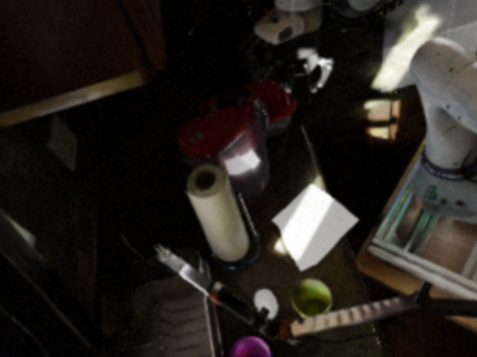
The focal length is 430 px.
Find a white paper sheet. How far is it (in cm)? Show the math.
Pixel: (310, 209)
Edges: (287, 248), (335, 200)
Size in the image = sqrt((335 - 287)^2 + (248 - 200)^2) = 68 px
Physical size ≈ 17.0 cm
Distance from the camera = focal length * physical size / size in the image = 430 * 17.0 / 68 = 107.5 cm
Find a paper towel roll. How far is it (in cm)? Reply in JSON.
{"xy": [214, 191], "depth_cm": 79.2}
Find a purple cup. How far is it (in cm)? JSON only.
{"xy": [251, 356], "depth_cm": 89.0}
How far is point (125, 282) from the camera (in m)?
0.991
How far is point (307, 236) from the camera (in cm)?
101.5
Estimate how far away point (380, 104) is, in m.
1.226
